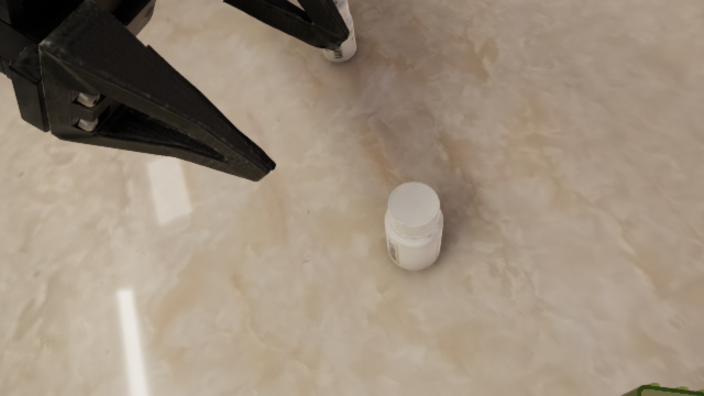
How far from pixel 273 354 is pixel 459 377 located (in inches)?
4.34

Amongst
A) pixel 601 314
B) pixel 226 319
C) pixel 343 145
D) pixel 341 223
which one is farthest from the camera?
pixel 343 145

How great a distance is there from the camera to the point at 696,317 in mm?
257

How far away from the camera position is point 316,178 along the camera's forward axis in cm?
33.5

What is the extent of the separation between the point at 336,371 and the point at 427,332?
5.9 cm

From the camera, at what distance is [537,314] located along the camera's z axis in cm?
26.9

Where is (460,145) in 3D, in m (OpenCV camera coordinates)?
(0.080, -0.038, 0.334)

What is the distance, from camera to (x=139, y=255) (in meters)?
0.321

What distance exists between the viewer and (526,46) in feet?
1.227

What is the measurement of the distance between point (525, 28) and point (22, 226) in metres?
0.433

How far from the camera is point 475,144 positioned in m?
0.333

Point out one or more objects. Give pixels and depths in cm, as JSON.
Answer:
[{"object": "white pill bottle", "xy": [415, 250], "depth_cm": 26.1}]

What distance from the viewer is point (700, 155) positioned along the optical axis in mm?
307

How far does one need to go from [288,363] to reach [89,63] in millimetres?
203

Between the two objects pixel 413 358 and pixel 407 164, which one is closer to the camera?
pixel 413 358

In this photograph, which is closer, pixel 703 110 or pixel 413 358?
pixel 413 358

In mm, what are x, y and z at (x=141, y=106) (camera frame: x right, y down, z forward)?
(-66, -29, 143)

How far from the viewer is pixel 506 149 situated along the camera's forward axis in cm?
32.8
